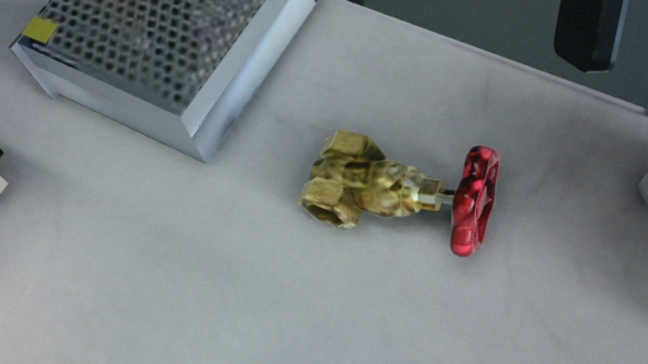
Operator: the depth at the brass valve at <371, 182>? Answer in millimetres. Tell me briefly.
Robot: Somewhere near 280 mm.
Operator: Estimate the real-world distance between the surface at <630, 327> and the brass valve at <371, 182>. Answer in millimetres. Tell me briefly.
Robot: 114 mm
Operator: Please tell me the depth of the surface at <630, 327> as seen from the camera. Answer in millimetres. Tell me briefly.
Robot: Roughly 270 mm.
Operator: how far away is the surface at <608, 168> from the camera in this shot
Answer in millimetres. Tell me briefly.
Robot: Close to 301 mm.
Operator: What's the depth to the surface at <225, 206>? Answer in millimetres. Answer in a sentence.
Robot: I'd say 311 mm.
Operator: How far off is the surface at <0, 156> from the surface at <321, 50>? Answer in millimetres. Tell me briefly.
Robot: Straight line: 155 mm.
